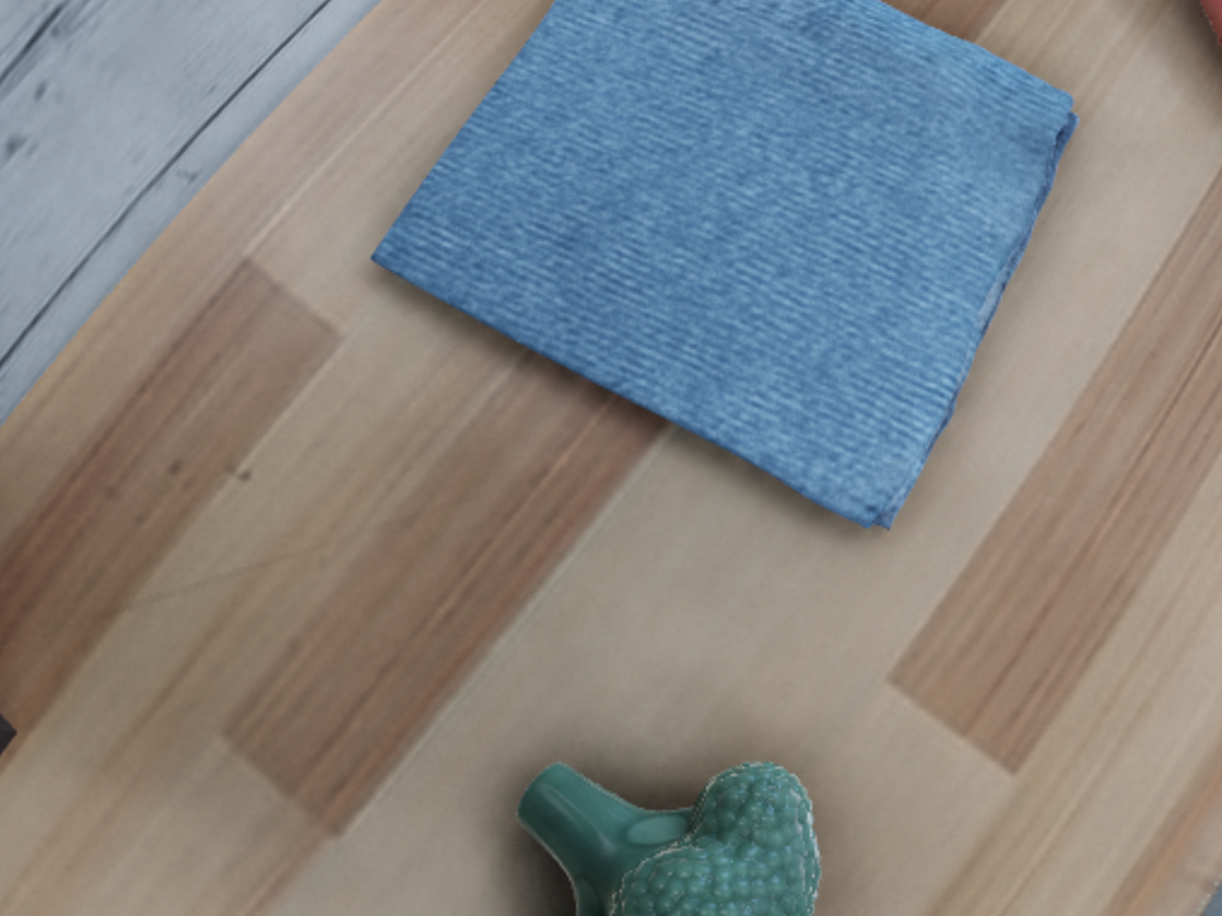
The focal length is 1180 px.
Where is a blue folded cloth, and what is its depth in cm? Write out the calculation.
Location: (719, 150)
Edges: (509, 65), (990, 324)
Size in pixels = √((990 - 509)² + (324 - 65)²) = 546 px
Real size ≈ 10.8 cm
Distance = focal length · real size / size in pixels = 1180 · 10.8 / 546 = 23.3 cm
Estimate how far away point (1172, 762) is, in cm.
19.9
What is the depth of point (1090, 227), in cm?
22.6
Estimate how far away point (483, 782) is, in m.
0.201
